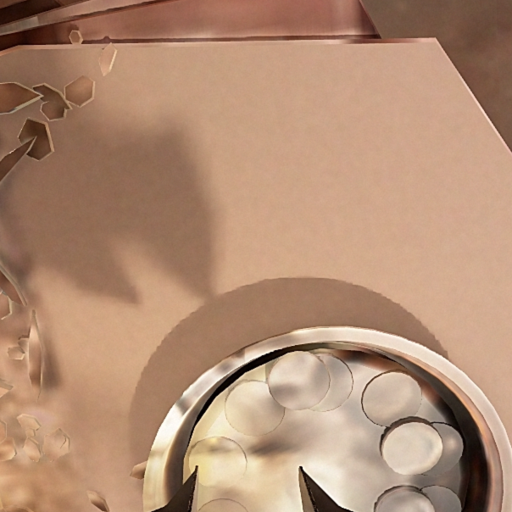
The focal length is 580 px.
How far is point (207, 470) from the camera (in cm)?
24.3
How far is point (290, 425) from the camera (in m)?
0.238
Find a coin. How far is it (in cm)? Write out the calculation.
Pixel: (308, 385)
Edges: (268, 387), (329, 373)
Size in the image = √((329 − 268)² + (387 − 373)²) = 63 px
Actual size ≈ 2.5 cm
Distance from the camera = focal length × actual size / size in the image = 580 × 2.5 / 63 = 23.0 cm
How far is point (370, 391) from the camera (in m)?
0.233
